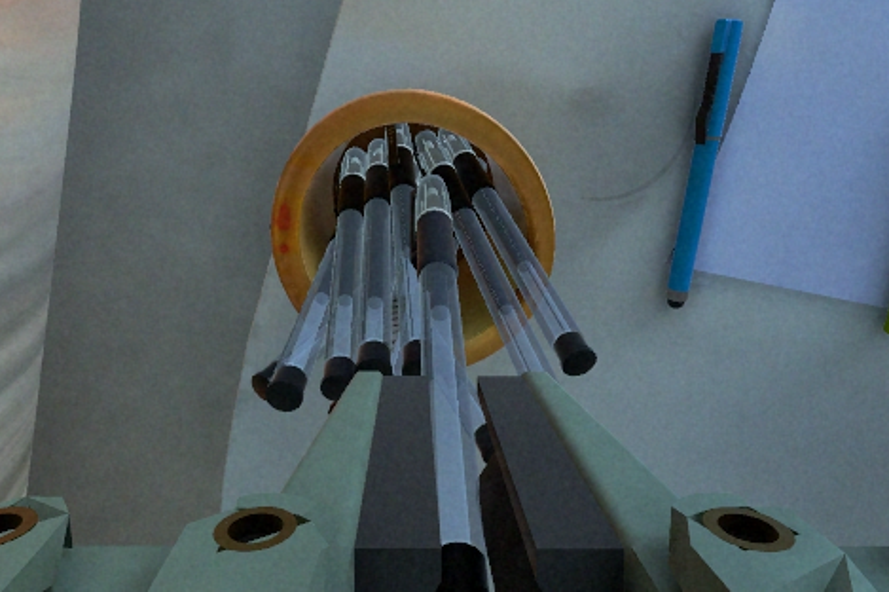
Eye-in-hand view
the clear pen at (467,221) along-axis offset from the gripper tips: 12 cm.
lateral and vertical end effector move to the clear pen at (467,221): Right by 1 cm; up by 3 cm.
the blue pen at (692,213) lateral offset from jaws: Right by 13 cm.
